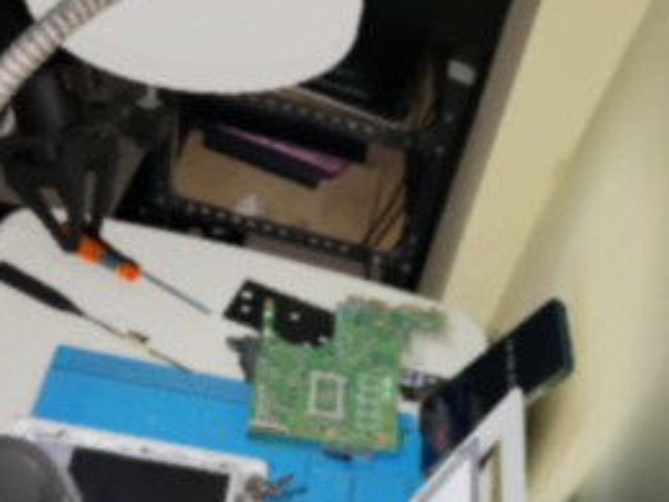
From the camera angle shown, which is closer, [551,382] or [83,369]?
[551,382]

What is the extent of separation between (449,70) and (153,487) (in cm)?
93.7

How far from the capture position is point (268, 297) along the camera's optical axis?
1032 mm

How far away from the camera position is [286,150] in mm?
1978

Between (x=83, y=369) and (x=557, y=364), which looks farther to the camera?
(x=83, y=369)

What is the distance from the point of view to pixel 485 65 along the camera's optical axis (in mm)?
1620

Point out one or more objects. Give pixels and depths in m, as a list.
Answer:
- orange screwdriver [93,253]: 0.938 m
- shelf rack [459,65]: 1.627 m
- thin black-handled screwdriver [24,287]: 0.974 m
- green motherboard [338,405]: 0.913 m

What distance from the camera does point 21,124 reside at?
90.2 cm

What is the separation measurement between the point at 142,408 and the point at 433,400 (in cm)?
23.4

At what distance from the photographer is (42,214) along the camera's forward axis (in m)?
0.93

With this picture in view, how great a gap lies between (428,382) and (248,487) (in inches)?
7.61

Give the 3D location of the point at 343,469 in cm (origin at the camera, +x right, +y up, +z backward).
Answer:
(0.7, -17.0, -89.8)

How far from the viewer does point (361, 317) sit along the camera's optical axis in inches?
39.18

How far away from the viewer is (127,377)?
92.9 cm

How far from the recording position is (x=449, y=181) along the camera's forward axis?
68.80 inches

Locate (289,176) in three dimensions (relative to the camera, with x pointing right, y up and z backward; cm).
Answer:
(-7.7, 12.6, -199.9)

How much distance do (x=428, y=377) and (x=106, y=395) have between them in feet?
0.88
